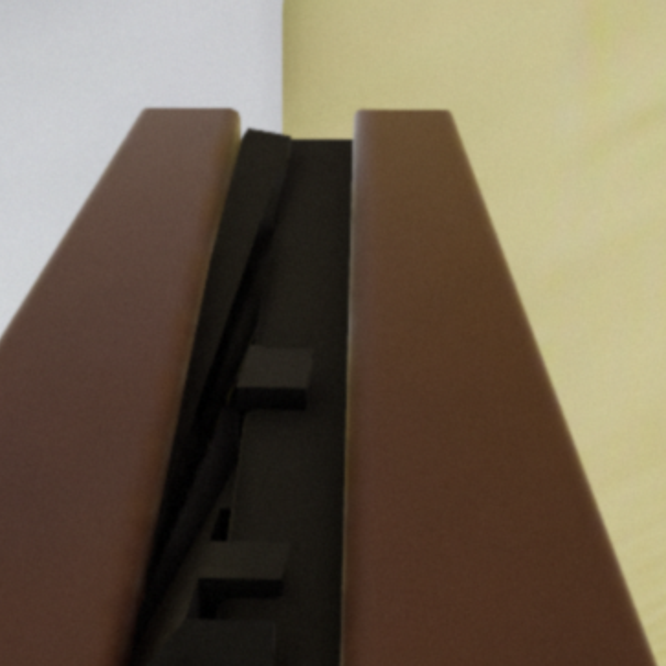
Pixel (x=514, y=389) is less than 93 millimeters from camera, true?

Yep.

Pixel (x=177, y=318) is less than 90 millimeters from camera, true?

Yep.

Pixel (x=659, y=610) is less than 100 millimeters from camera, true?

Nope.

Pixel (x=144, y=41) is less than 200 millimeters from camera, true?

Yep.

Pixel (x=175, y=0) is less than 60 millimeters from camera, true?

Nope.

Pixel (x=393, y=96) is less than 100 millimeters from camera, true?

Nope.

